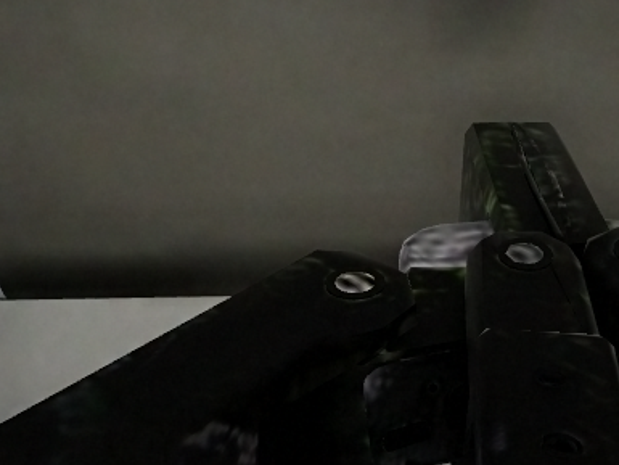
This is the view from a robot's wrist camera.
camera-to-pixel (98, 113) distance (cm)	19
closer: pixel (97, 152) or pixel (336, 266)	pixel (336, 266)
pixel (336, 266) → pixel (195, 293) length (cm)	12
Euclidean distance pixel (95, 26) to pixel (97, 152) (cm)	3
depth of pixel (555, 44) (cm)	18
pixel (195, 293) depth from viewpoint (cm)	24
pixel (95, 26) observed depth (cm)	17
